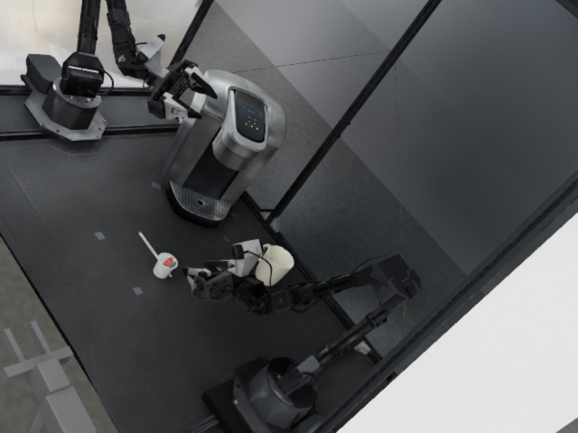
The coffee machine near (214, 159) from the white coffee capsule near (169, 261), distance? 0.35 m
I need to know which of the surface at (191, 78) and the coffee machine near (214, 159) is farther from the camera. the coffee machine near (214, 159)
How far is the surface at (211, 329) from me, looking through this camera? 1.54 m
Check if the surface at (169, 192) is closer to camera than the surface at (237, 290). nope
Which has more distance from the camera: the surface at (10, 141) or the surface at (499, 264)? the surface at (10, 141)
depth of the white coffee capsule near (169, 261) 1.56 m
